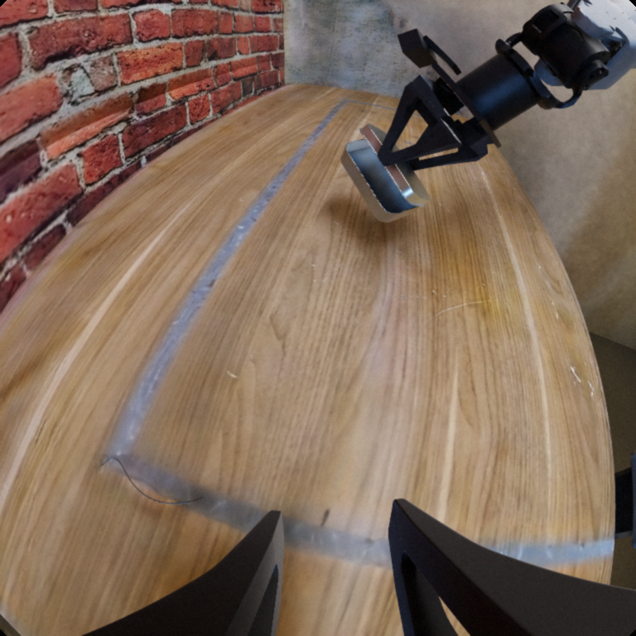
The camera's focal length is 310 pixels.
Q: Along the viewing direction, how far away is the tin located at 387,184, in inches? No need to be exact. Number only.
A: 12
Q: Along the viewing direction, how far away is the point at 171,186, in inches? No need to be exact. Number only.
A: 16
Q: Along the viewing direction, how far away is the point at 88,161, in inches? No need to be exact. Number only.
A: 13
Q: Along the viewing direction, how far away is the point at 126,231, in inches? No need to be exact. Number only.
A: 13
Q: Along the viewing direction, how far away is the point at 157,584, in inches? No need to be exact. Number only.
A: 5
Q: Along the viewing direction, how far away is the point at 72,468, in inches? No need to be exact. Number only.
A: 7
